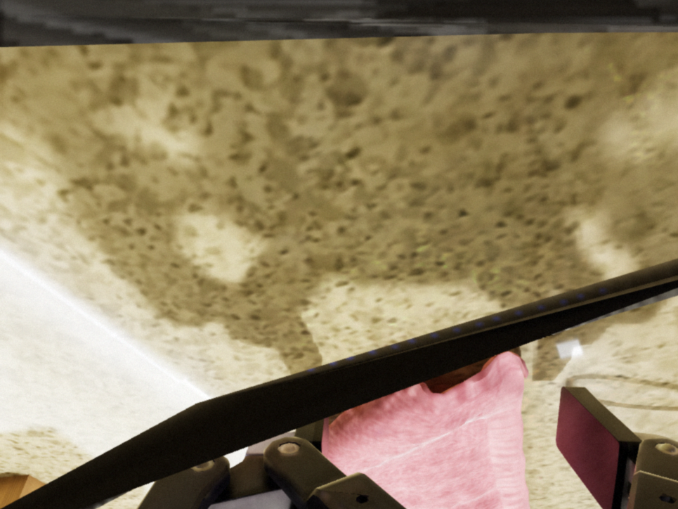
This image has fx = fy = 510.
The gripper's vertical error to the surface at (152,411), expressed in its own frame, is 1 cm down.
The surface at (152,411) appears at a camera distance of 19 cm.
The gap between the jaw tips and the surface at (635,401) is about 8 cm.
In the left-right direction, the surface at (152,411) is displaced from the claw by 10 cm left.
